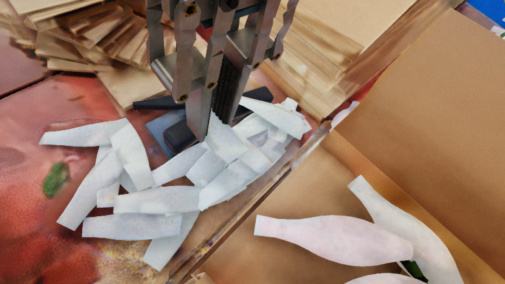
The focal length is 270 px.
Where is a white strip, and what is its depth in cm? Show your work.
Pixel: (223, 144)
Endpoints: (210, 148), (231, 127)
Size in pixels = √((231 - 210)² + (148 - 127)²) = 30 px
Actual size ≈ 2.6 cm
Distance = focal length · actual size / size in pixels = 270 · 2.6 / 30 = 23.4 cm
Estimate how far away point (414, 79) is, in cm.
16.6
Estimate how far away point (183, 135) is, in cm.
28.1
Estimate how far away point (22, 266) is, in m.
0.23
